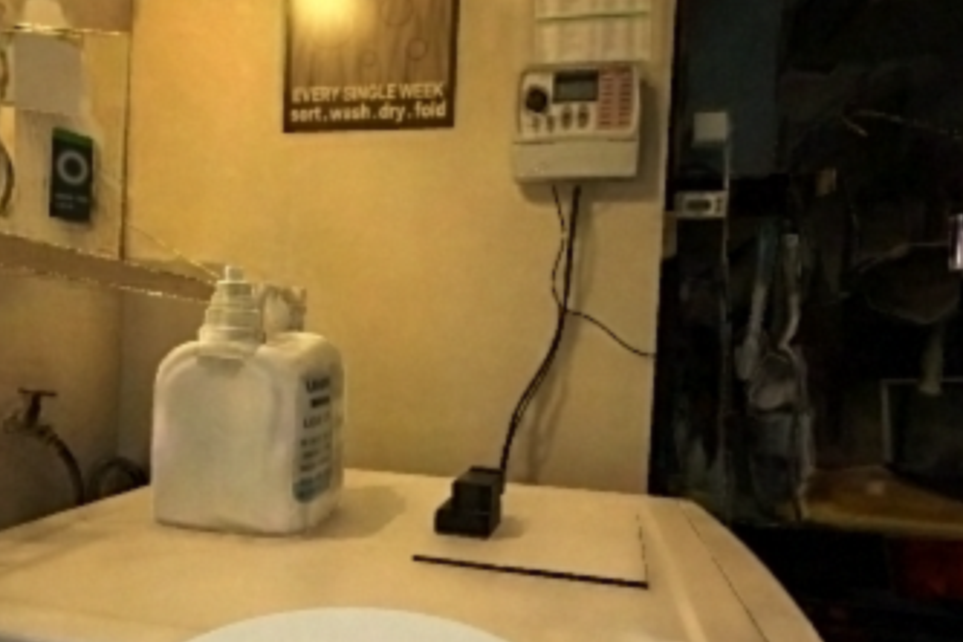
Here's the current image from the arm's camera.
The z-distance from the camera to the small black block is 75.3 cm.
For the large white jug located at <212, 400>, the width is 20.8 cm.
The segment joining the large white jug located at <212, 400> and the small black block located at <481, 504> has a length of 28.7 cm.
